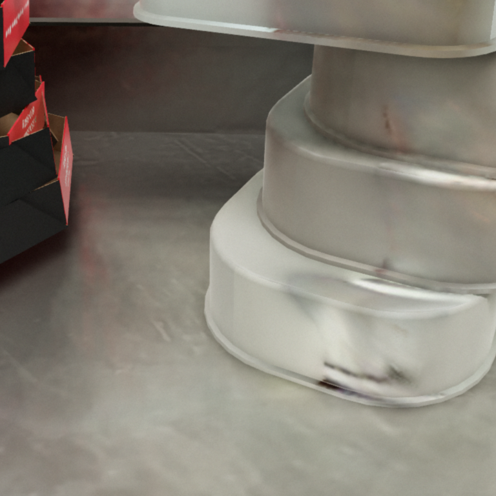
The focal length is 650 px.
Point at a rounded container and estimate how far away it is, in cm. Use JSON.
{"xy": [292, 329], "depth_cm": 37.6}
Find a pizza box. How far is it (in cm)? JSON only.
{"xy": [33, 165], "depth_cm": 45.4}
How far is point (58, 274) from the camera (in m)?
0.48
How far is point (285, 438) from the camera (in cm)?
35.7
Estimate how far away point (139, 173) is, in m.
0.62
